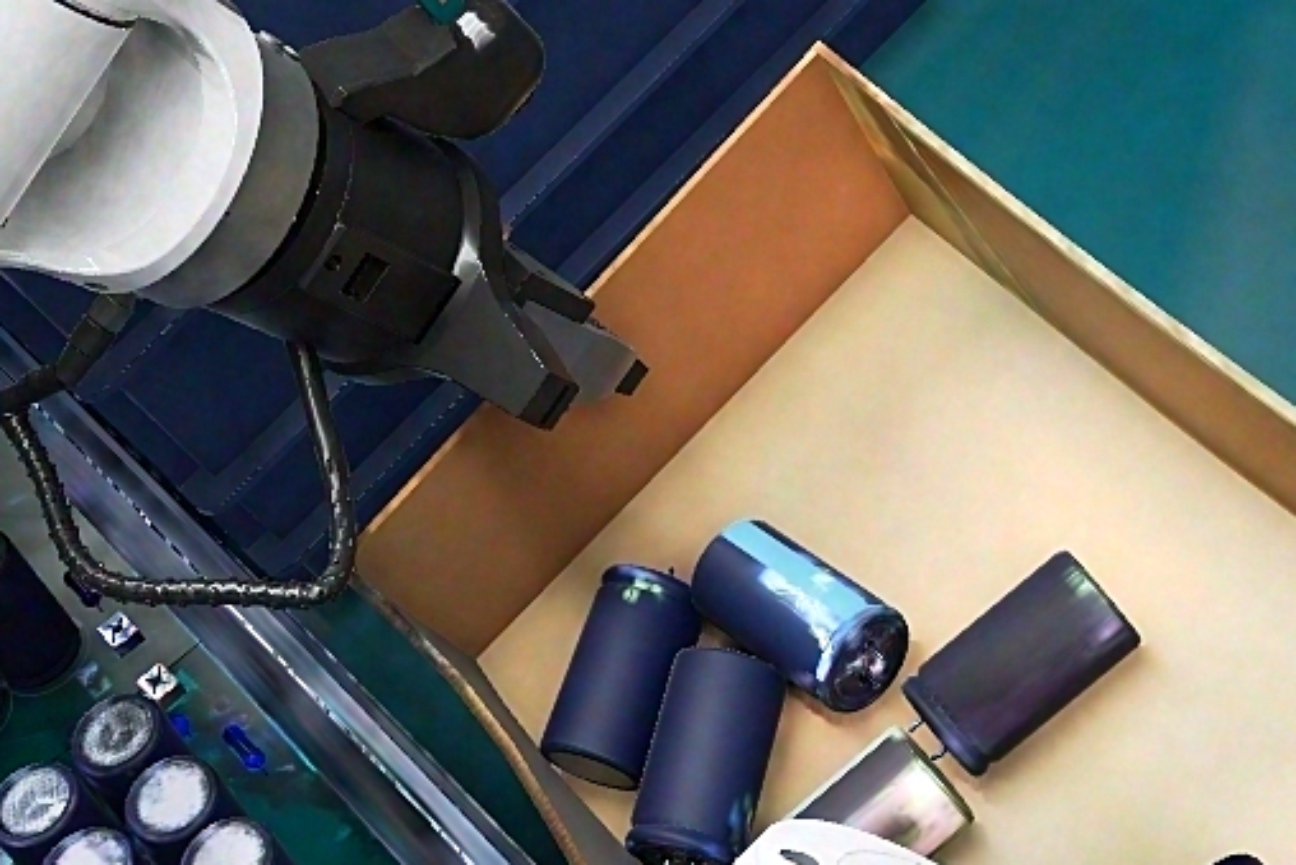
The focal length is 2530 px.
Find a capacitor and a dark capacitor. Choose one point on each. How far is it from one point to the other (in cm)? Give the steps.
Capacitor: at (707, 771), depth ≈ 73.3 cm
Dark capacitor: at (983, 667), depth ≈ 70.6 cm
Offset in the image plane ≈ 8.4 cm
Depth offset = 73.3 - 70.6 = 2.7 cm
Distance = √(offset in the image plane² + depth offset²) = √(8.4² + 2.7²) = 8.8 cm
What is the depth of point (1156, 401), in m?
0.752
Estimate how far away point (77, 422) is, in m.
1.096
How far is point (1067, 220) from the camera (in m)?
0.936
